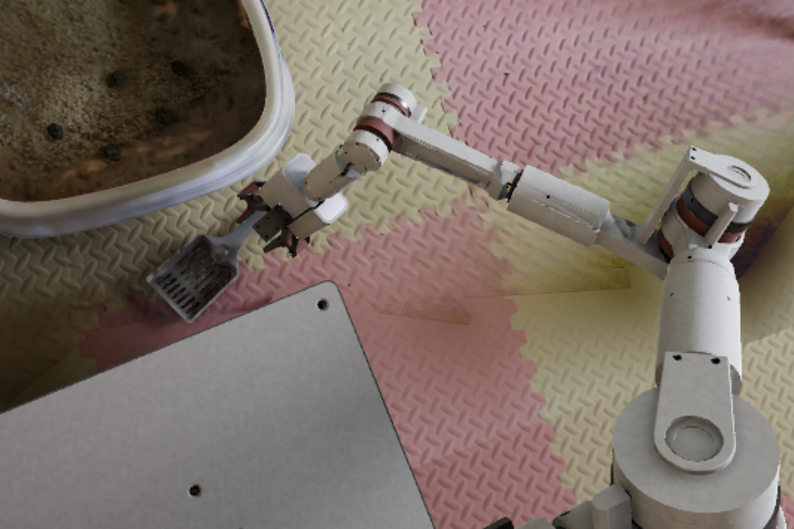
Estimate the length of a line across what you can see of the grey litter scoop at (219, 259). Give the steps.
Physical size ≈ 8.2 cm
Opposite edges: (195, 235), (236, 276)
Size in the image = √((236 − 195)² + (276 − 235)²) = 58 px
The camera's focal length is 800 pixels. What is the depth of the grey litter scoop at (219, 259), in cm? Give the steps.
Distance = focal length × physical size ÷ size in the image = 800 × 8.2 ÷ 58 = 113.1 cm
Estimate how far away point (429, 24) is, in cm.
126.9
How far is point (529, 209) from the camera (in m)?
0.826
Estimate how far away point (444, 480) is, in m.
1.139
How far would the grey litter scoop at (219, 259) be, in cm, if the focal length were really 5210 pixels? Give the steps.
Distance = focal length × physical size ÷ size in the image = 5210 × 8.2 ÷ 58 = 736.6 cm
